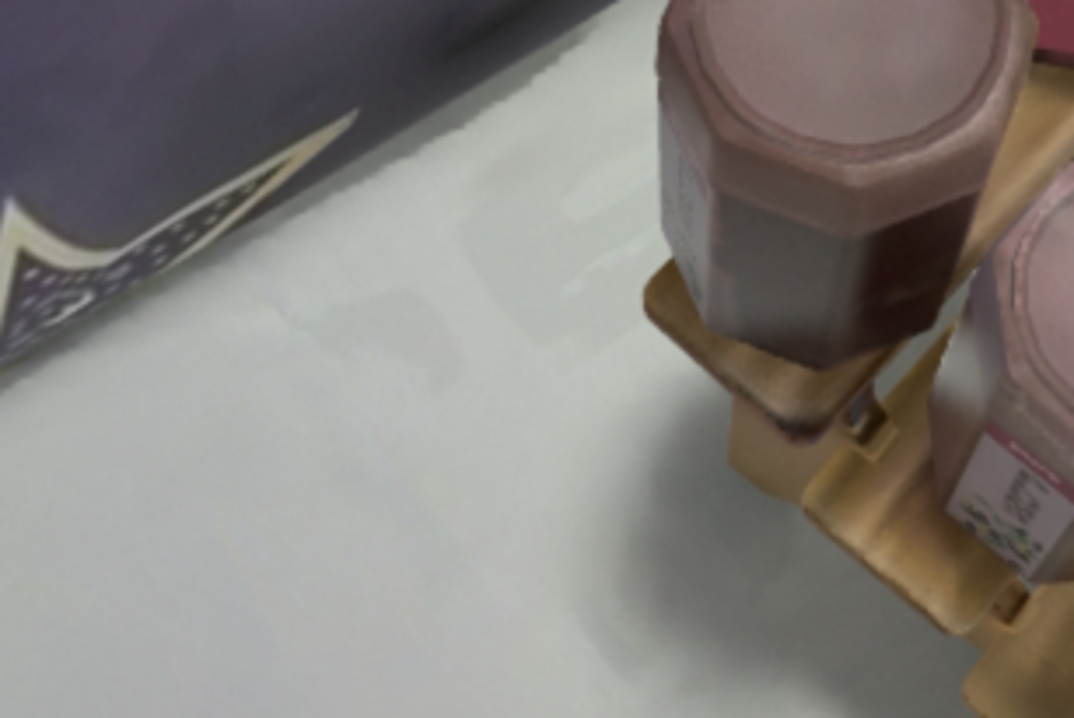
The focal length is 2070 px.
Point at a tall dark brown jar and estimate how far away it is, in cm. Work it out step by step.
Position in the image: (781, 281)
Edge pixels: (661, 201), (947, 294)
Apparent size = sqrt((947 - 661)**2 + (294 - 201)**2) = 301 px
True size ~ 6.5 cm
Depth = focal length * true size / apparent size = 2070 * 6.5 / 301 = 44.7 cm
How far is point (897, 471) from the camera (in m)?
0.52
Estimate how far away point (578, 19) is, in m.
0.66
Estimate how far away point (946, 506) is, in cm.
50.2
